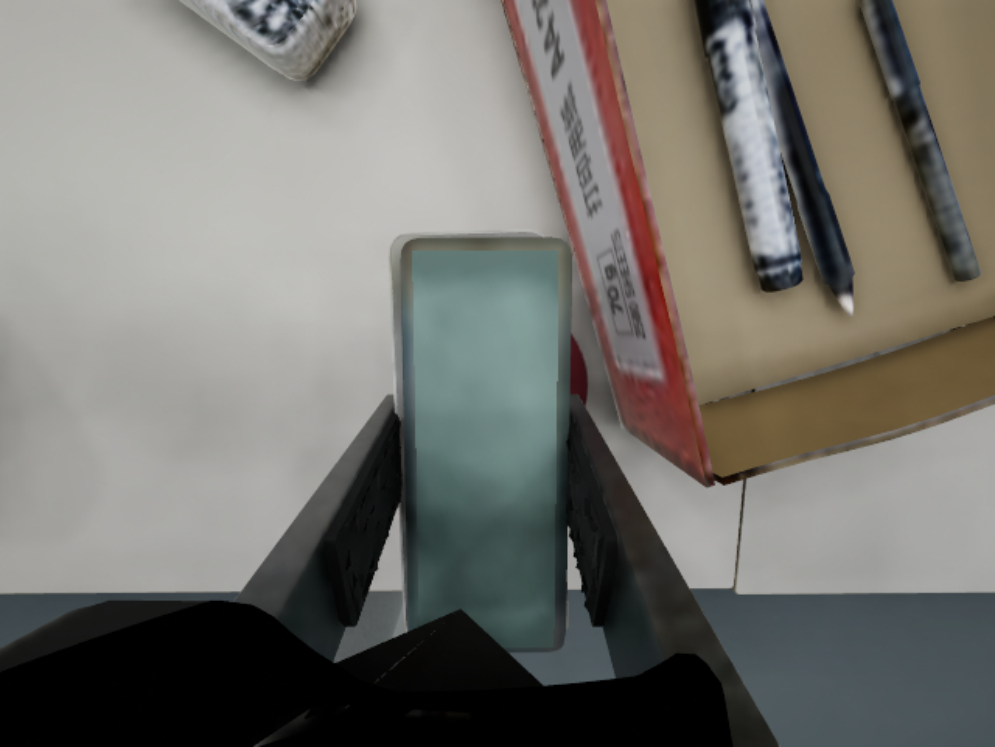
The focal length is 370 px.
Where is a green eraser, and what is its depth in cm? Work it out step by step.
Position in the image: (487, 360)
Endpoints: (399, 441), (565, 441)
Apparent size = 565 - 399 = 166 px
True size ≈ 4.0 cm
Distance = focal length · true size / apparent size = 370 · 4.0 / 166 = 8.9 cm
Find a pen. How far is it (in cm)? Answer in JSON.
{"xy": [776, 227], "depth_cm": 15.8}
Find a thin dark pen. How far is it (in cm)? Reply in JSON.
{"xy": [905, 73], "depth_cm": 15.7}
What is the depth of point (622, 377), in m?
0.167
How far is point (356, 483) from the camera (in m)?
0.072
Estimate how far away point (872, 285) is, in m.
0.177
